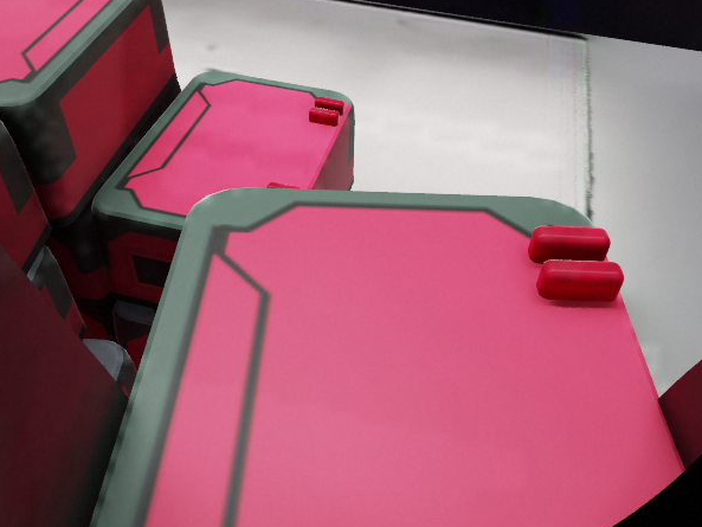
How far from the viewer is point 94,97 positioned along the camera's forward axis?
0.737 ft

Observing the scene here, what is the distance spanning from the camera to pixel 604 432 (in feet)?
0.278

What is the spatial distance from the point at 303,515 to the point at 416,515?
0.042ft

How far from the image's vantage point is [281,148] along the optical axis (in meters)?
0.256

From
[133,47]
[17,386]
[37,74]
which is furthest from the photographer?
[133,47]

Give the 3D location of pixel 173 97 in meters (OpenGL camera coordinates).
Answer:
(-0.075, 0.070, -0.289)

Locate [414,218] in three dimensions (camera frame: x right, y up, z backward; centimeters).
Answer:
(1.1, 0.8, -11.6)

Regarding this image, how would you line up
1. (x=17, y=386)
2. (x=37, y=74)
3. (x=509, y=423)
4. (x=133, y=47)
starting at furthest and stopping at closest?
1. (x=133, y=47)
2. (x=37, y=74)
3. (x=509, y=423)
4. (x=17, y=386)

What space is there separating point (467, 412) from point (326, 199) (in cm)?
4.9

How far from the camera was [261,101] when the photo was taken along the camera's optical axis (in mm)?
279

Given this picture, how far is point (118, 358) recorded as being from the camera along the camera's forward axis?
238 millimetres

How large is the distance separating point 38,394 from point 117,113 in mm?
197

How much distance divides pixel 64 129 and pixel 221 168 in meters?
0.056

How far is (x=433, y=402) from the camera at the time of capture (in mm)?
88

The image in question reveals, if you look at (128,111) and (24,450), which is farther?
(128,111)

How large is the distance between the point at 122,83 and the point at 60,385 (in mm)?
196

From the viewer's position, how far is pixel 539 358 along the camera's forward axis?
9.4 centimetres

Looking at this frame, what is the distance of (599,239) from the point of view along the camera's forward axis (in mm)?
105

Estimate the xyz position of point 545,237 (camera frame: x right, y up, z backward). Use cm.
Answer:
(3.0, 0.4, -10.5)

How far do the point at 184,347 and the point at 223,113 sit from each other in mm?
194

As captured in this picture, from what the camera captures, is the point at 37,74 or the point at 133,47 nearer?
the point at 37,74

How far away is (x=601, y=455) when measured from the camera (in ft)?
0.270

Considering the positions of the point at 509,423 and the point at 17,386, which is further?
the point at 509,423
